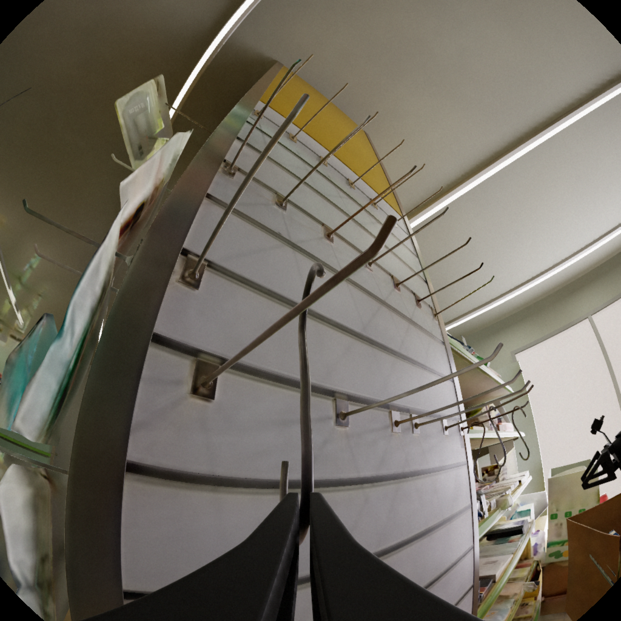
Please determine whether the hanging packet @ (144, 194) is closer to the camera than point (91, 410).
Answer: no
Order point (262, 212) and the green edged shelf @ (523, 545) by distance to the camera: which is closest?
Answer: point (262, 212)
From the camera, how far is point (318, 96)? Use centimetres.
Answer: 116.3 cm
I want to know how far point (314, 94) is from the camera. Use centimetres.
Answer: 113.1 cm
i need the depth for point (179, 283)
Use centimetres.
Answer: 24.4 cm
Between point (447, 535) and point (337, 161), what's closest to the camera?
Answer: point (447, 535)
